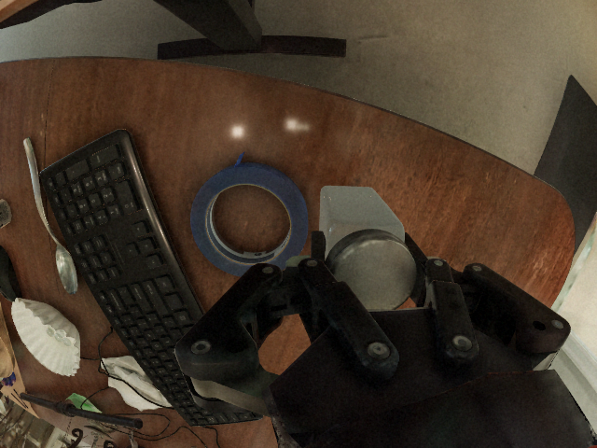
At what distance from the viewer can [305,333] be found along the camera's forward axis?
1.104ft

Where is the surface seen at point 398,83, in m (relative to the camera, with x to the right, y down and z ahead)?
(0.353, -0.494, 0.905)

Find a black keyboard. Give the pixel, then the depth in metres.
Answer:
(121, 238), 0.275 metres

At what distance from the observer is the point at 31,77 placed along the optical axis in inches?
8.56

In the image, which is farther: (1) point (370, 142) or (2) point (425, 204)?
(2) point (425, 204)

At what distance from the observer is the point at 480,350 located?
72 millimetres

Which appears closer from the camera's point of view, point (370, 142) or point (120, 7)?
point (370, 142)

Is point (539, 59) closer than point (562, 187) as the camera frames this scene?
Yes

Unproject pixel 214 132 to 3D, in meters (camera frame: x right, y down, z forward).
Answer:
(-0.078, -0.085, 0.253)

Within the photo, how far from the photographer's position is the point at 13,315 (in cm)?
30.2

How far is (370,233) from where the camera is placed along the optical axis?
128 millimetres

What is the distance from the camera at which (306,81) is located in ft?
2.995

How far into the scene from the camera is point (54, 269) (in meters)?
0.312

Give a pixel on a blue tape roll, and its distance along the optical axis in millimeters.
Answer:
(206,199), 251 millimeters

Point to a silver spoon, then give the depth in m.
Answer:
(62, 262), 0.301 m

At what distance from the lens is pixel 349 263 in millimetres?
127

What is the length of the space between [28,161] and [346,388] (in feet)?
1.372

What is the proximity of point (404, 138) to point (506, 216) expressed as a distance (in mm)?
162

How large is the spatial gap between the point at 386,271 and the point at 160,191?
0.237m

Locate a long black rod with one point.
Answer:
(109,419)
